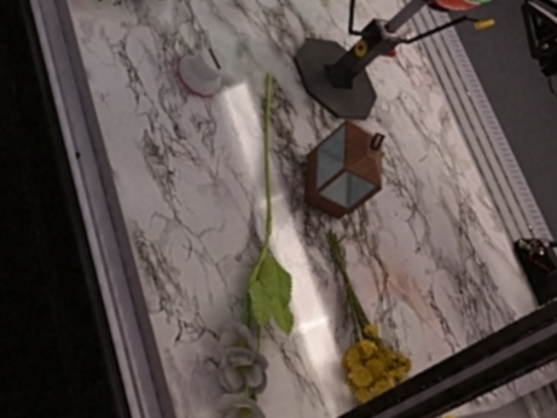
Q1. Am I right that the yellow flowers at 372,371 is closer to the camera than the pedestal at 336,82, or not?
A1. yes

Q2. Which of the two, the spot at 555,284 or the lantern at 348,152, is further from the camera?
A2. the spot at 555,284

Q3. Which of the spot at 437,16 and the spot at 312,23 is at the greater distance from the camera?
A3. the spot at 437,16

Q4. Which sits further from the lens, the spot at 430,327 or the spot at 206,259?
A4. the spot at 430,327

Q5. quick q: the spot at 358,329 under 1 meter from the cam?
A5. no

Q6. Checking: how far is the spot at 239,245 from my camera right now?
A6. 1.19 meters

